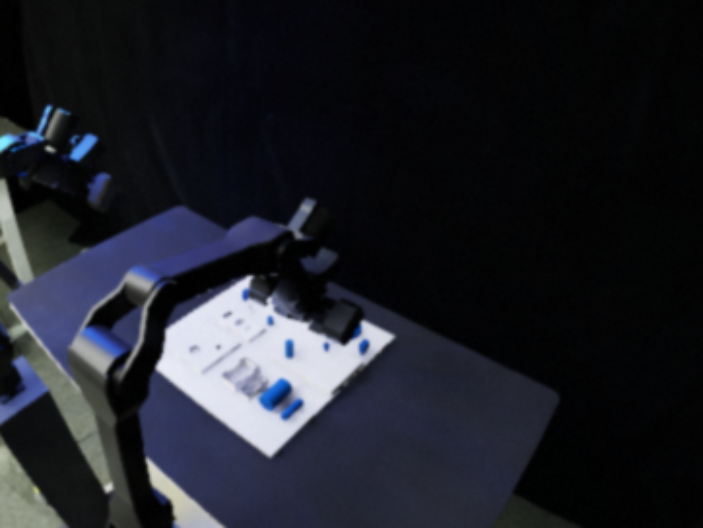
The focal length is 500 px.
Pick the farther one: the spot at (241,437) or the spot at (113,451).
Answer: Of the spot at (241,437) and the spot at (113,451), the more distant from the viewpoint is the spot at (241,437).
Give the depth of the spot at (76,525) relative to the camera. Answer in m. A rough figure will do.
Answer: From the viewpoint of this photo, the spot at (76,525) is 1.00 metres away.
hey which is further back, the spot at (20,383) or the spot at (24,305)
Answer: Between the spot at (20,383) and the spot at (24,305), the one lying at greater depth is the spot at (24,305).
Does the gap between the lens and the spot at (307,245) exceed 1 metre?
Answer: nope
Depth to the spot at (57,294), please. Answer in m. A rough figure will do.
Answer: From the viewpoint of this photo, the spot at (57,294) is 1.08 metres away.
